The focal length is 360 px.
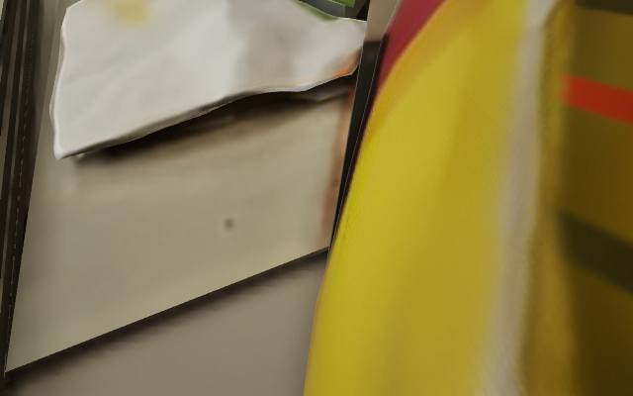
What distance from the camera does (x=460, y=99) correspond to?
0.08 meters

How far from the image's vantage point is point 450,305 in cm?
5.3

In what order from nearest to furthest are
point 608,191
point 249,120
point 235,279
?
1. point 608,191
2. point 235,279
3. point 249,120

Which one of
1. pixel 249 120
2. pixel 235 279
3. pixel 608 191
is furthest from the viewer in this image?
pixel 249 120

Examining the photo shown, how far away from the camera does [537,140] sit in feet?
0.21

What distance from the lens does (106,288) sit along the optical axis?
99 mm

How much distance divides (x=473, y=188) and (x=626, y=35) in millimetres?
45

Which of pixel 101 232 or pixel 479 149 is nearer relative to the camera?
pixel 479 149

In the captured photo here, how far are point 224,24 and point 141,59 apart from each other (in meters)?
0.03

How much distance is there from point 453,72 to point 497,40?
12 mm

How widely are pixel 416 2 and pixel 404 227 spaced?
0.07 meters

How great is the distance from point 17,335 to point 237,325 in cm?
5.7

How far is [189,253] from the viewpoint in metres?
0.10

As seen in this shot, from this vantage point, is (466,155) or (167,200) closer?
(466,155)

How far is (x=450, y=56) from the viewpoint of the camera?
83 mm

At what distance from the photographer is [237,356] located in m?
0.09

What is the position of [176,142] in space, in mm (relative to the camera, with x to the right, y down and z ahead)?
(-48, -19, 125)

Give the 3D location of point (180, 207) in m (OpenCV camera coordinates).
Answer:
(-0.041, 0.003, 0.111)

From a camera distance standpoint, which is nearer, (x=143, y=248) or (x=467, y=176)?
(x=467, y=176)

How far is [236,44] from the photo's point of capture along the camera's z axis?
126 mm

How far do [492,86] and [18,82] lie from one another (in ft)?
0.56

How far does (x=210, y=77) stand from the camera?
119 mm

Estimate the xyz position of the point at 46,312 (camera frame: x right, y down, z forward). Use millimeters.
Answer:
(-72, 30, 97)
